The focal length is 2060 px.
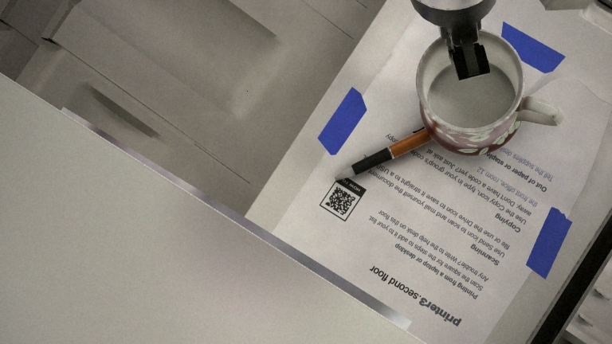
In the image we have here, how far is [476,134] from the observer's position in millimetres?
1769

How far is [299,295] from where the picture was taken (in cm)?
104.1

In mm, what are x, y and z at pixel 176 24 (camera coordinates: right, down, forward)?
(-123, -140, 1953)

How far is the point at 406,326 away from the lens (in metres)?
1.158

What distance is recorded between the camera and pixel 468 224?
72.94 inches

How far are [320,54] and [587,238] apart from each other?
12.75 inches

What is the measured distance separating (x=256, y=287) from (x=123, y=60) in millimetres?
905

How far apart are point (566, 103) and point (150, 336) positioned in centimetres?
88.7

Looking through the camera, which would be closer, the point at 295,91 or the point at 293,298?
the point at 293,298

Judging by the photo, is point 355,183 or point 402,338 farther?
point 355,183

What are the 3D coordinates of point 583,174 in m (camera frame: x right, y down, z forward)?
(0.248, 0.002, 1.844)

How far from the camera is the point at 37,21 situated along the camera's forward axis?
2005 mm

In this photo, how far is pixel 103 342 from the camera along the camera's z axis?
1044 millimetres

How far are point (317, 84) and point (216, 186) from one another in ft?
0.457

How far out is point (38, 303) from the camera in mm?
1051

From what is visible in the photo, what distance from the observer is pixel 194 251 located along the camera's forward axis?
3.443ft

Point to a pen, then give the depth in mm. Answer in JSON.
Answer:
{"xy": [385, 153], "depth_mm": 1858}
